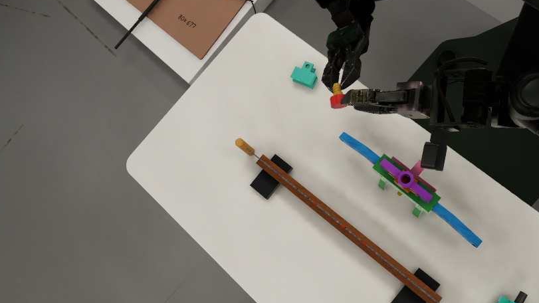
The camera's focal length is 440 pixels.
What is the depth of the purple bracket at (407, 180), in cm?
95.1
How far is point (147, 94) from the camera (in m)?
2.23
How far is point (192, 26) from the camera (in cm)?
212.2
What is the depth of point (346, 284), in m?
1.06
